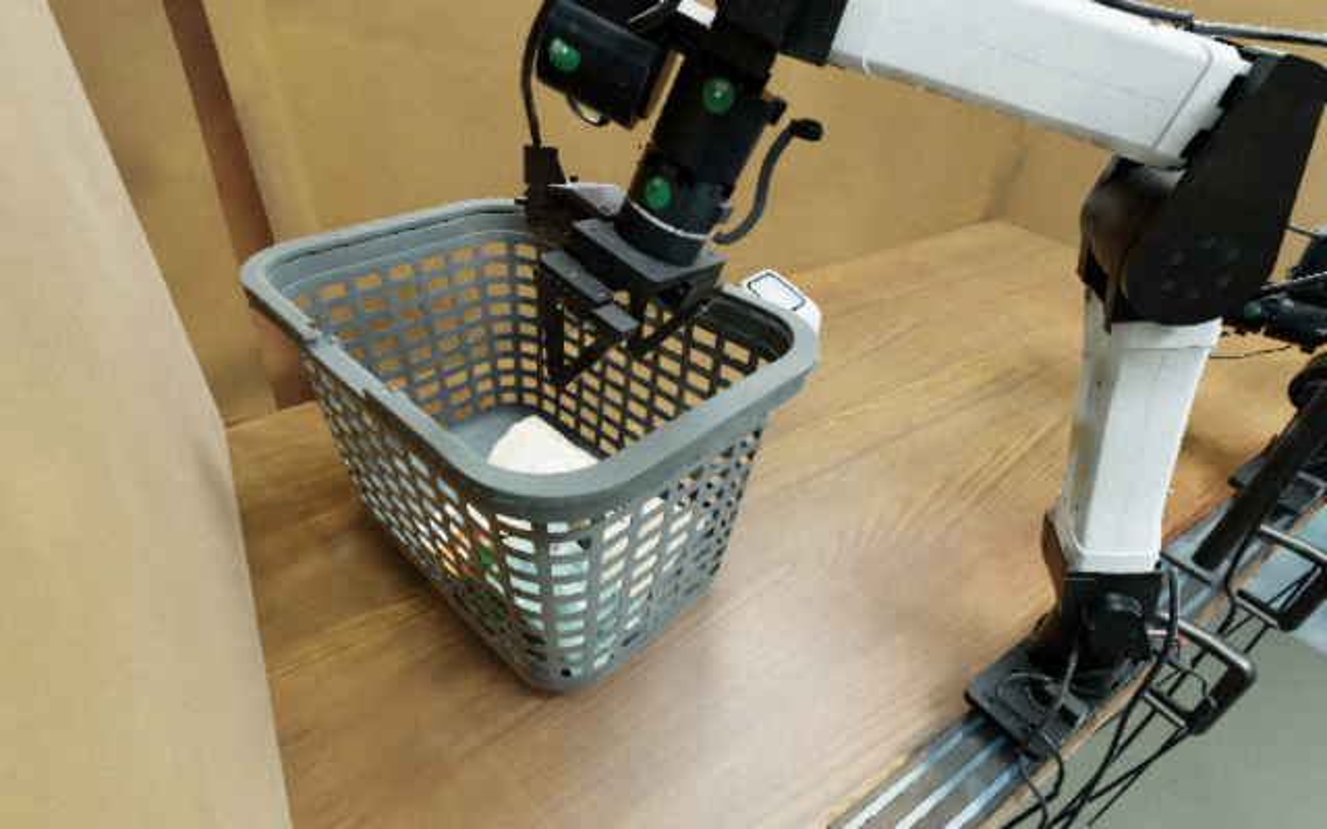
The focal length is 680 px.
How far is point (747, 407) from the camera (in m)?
0.440
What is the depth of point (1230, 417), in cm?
96.6
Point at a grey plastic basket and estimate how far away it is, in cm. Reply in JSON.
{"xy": [438, 461], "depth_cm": 39.3}
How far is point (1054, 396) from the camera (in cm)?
98.8
